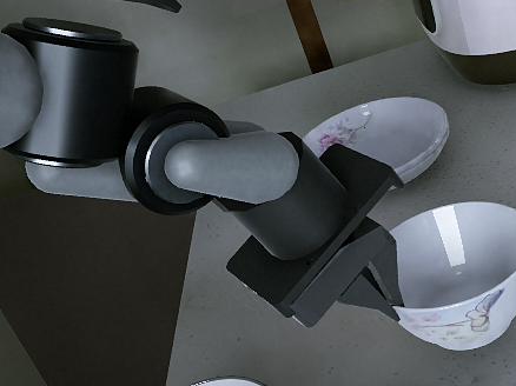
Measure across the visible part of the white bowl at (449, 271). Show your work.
Actual size ≈ 10.3 cm
Opposite edges: (461, 202), (464, 349)
Size in pixels = sqrt((464 - 461)^2 + (349 - 202)^2) = 147 px
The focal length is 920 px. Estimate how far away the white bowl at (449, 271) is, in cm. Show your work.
Distance = focal length * actual size / size in pixels = 920 * 10.3 / 147 = 64.5 cm
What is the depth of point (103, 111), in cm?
41.9
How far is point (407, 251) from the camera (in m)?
0.64
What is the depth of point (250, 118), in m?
1.08
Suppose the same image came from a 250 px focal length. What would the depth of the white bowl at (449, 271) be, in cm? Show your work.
Distance = focal length * actual size / size in pixels = 250 * 10.3 / 147 = 17.5 cm
